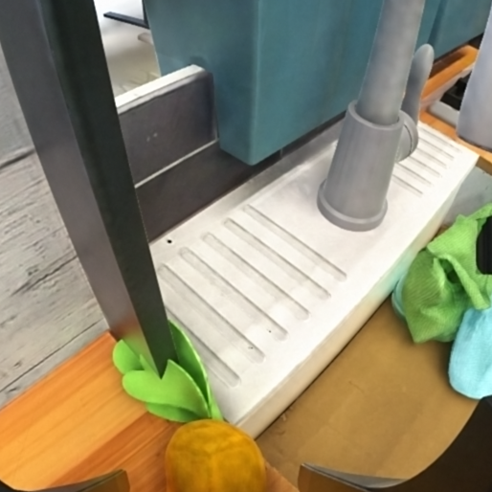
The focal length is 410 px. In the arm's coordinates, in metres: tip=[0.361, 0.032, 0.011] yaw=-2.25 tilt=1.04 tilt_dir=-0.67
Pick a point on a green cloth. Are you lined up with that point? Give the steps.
Green cloth: pixel (476, 254)
Where the gripper would land if it went straight down: (214, 486)
Offset right in the picture ~ 0.198 m
Offset up in the picture ~ 0.137 m
Picture right, in the arm's axes = (cos(yaw), sin(yaw)) = (cos(-2.25), sin(-2.25)) = (-0.628, -0.778)
Picture up, in the arm's axes = (-sin(yaw), cos(yaw)) = (0.778, -0.628)
Move = offset right * picture right + offset up * picture up = 0.198 * (-0.628, -0.778) + 0.137 * (0.778, -0.628) = (-0.018, -0.240) m
New position = tip + move = (0.361, 0.032) + (-0.018, -0.240) = (0.343, -0.208) m
Distance to move = sqrt((-0.018)**2 + (-0.240)**2) = 0.241 m
Lined up (within 0.02 m)? 0.241 >= 0.02, so no
